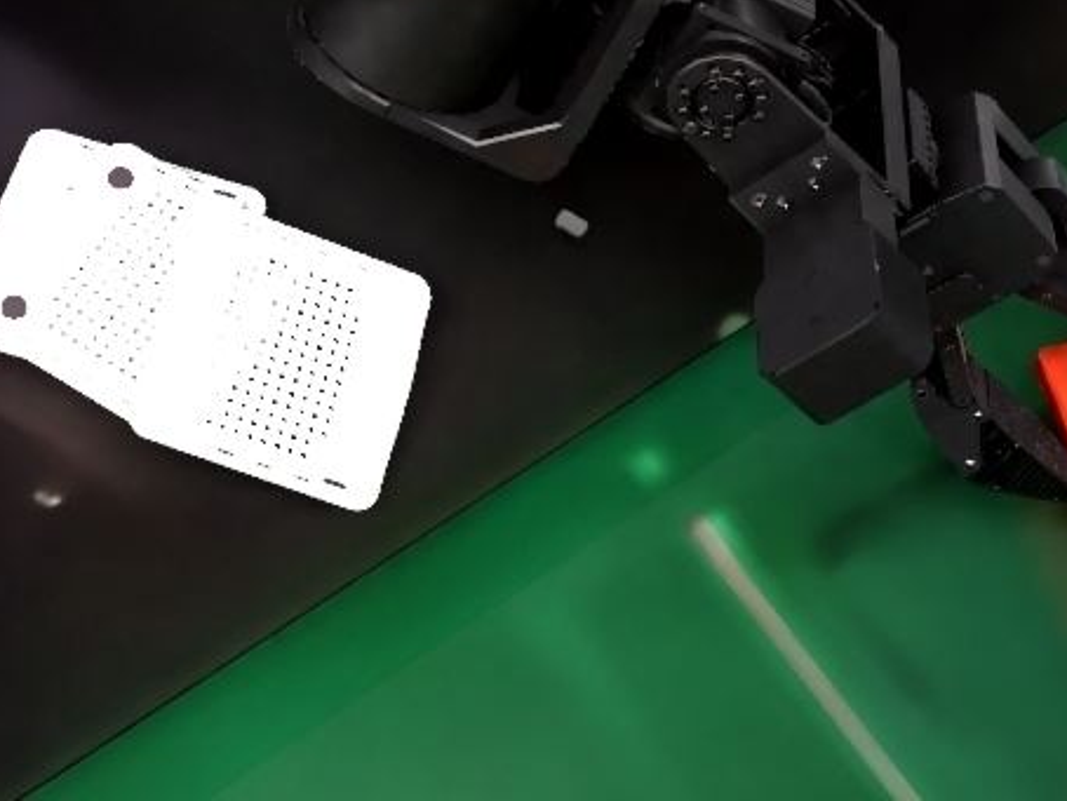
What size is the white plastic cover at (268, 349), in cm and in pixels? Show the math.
Real span ≈ 10.2 cm
Endpoints: (159, 313), (408, 396)
Span in pixels = √((408 - 159)² + (396 - 313)²) = 262 px
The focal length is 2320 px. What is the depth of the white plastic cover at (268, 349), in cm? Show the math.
Distance from the camera = focal length · real span / span in pixels = 2320 · 10.2 / 262 = 90.3 cm
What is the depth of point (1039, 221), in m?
0.787
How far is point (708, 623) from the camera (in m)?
0.893
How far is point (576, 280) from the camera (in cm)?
95.3
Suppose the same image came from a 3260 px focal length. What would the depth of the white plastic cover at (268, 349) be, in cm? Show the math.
Distance from the camera = focal length · real span / span in pixels = 3260 · 10.2 / 262 = 126.9 cm
